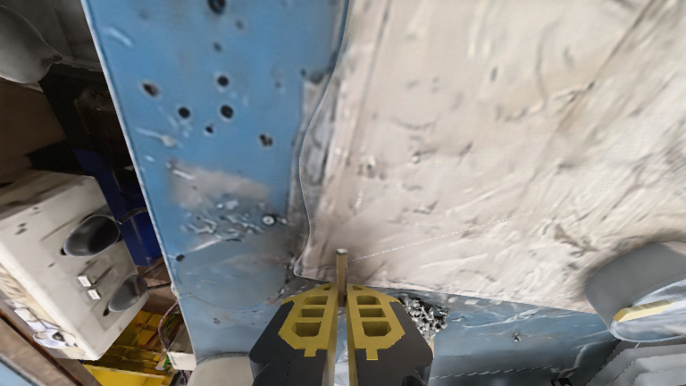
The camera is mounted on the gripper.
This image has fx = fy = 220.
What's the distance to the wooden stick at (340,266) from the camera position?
Approx. 11.0 cm
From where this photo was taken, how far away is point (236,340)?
Approx. 17.6 cm
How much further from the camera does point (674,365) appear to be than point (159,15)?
Approx. 8.2 cm
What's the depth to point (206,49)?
Approx. 7.3 cm
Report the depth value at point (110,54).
Approx. 7.3 cm
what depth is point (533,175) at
Approx. 9.0 cm
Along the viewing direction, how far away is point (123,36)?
Approx. 7.1 cm
